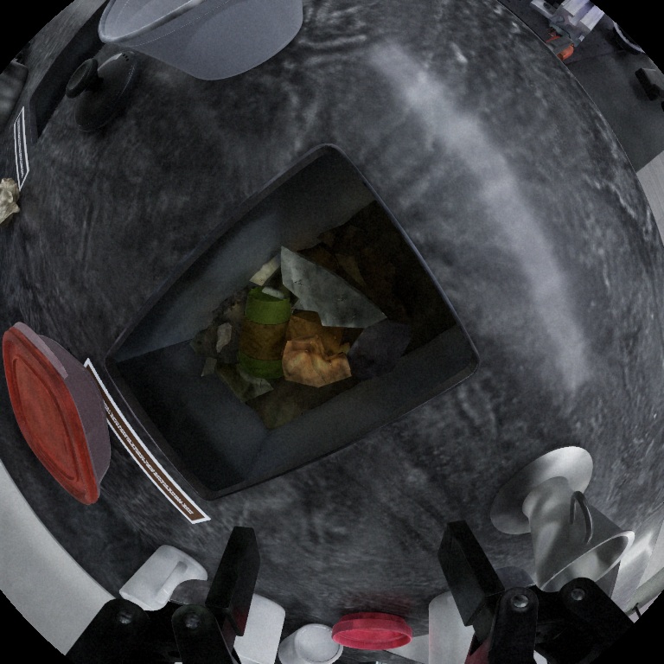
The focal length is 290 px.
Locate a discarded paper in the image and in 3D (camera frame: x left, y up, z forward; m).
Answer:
[296,269], at (0.039, 0.069, 0.313)

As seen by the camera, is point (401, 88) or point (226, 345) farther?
point (226, 345)

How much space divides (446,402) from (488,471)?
0.065 m

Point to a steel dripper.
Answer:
(562, 505)

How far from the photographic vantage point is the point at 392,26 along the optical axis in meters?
0.102

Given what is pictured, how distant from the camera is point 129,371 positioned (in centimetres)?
33.4

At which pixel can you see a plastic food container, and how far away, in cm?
[59, 357], 16.8 cm

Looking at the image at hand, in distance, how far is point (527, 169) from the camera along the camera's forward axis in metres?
0.114

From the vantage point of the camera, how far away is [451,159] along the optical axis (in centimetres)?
12.1

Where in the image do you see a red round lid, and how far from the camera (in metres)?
[379, 628], 0.189 metres

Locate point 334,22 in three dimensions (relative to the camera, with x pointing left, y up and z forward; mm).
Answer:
(-1, 194, 106)

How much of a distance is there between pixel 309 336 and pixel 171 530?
289mm

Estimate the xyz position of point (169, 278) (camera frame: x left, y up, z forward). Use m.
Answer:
(0.103, 0.034, 0.163)

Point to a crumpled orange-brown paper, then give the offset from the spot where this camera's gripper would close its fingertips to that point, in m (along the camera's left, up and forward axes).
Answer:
[301, 354], offset (0.044, 0.051, 0.255)

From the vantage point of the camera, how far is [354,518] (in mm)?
180

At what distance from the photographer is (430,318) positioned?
1.382 ft

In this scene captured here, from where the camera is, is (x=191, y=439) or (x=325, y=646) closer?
(x=325, y=646)

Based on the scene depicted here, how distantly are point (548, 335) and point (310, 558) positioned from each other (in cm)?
25.3

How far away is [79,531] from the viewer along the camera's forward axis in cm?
18.4

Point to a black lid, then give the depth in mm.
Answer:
[113,97], 119 mm

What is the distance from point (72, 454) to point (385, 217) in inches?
18.57

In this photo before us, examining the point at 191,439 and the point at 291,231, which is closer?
the point at 291,231

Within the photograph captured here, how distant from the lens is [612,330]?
4.82 inches
